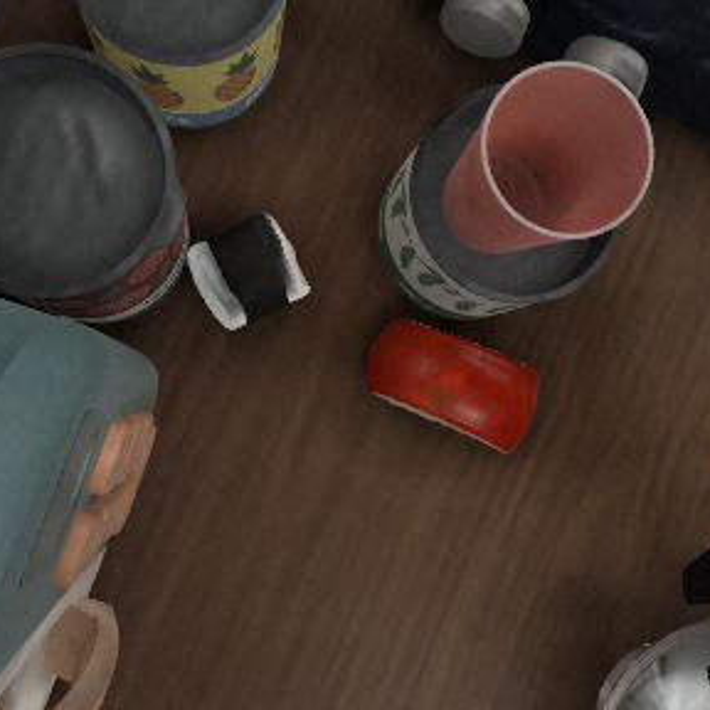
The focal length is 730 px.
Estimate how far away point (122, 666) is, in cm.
24.9
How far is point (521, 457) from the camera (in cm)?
26.7
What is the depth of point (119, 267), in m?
0.177
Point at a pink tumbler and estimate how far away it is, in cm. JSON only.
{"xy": [514, 171], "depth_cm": 22.3}
